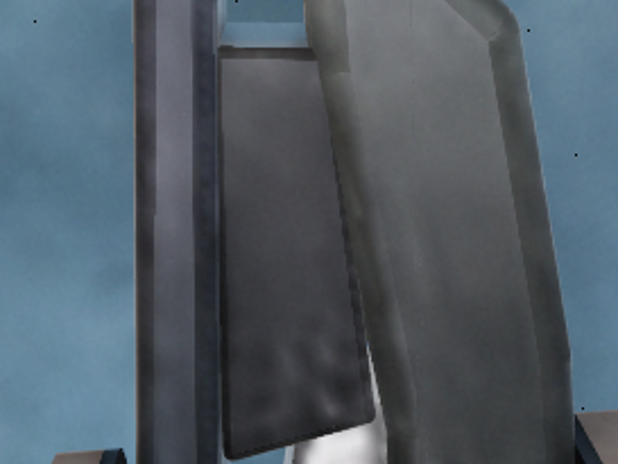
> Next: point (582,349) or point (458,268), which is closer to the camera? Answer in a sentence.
That would be point (458,268).
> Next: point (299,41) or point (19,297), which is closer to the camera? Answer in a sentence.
That would be point (299,41).
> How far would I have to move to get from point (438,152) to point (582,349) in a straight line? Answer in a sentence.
It comes to 0.100 m.
